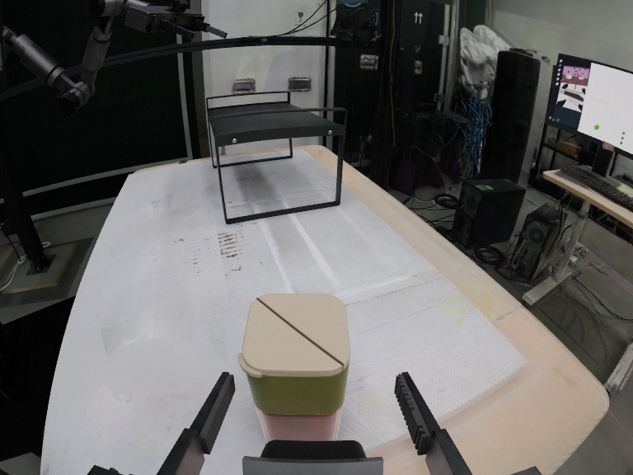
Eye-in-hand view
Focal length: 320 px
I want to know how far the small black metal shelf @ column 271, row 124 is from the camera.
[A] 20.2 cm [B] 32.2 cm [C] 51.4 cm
[C]
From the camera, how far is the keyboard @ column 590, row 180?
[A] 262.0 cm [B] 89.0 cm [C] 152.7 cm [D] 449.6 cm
[B]
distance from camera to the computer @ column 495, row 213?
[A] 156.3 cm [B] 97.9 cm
[A]
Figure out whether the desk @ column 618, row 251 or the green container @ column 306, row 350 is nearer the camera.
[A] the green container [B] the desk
[A]
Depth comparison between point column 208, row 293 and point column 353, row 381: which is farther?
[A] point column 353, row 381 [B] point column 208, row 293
[B]
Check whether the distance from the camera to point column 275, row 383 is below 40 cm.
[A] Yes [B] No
[A]
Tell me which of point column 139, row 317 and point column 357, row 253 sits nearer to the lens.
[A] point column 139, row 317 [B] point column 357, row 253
[A]
